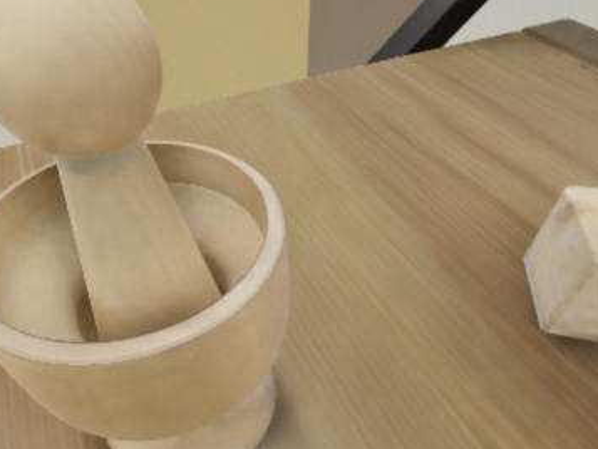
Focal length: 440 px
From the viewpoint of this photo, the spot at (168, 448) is 0.084 meters away.
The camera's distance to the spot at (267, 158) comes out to 0.181 meters.
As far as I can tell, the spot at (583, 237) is 0.109 meters from the camera.
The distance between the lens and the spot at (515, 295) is 0.130 meters.
